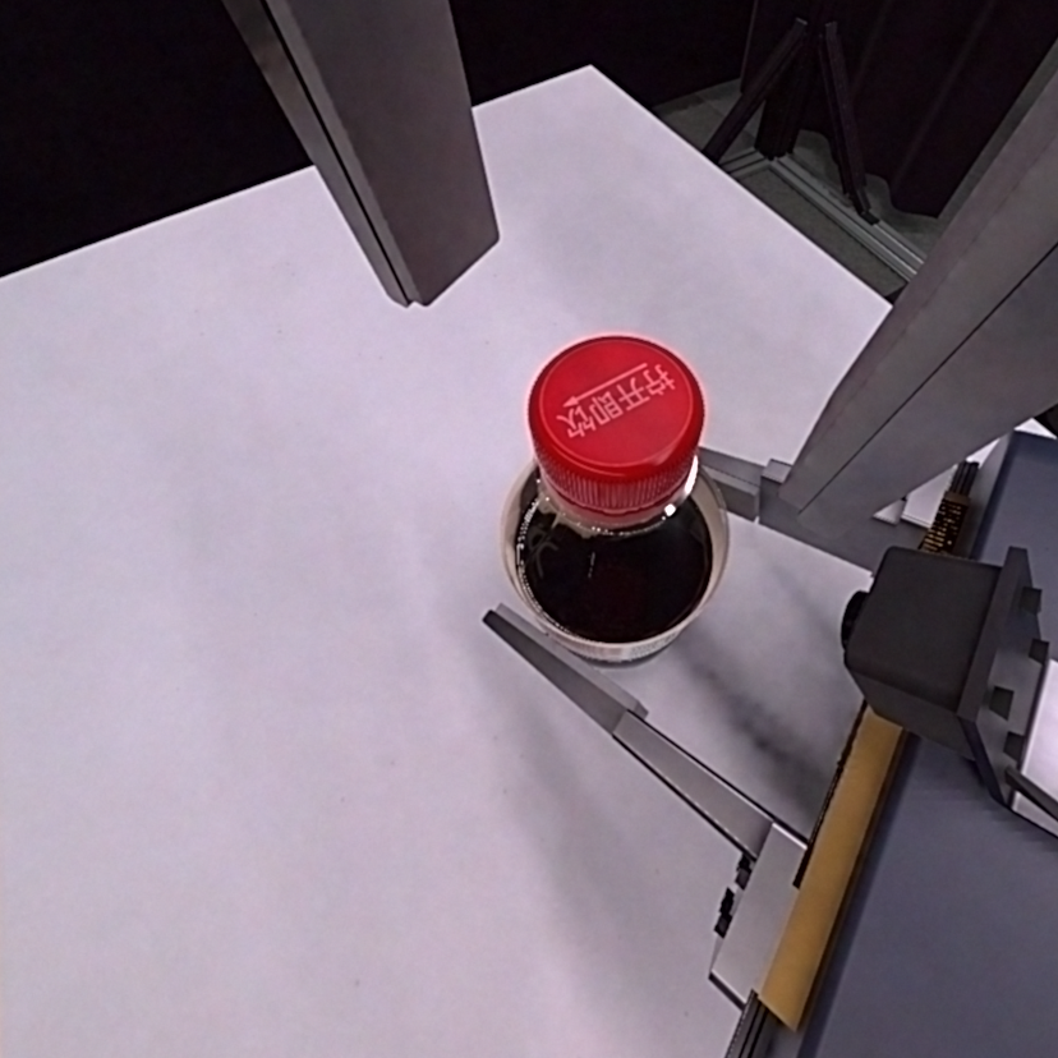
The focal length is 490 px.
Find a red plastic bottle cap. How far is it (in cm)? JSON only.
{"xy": [607, 395], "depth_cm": 7.9}
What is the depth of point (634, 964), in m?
0.166
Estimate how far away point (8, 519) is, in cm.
25.5
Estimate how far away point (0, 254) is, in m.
0.907
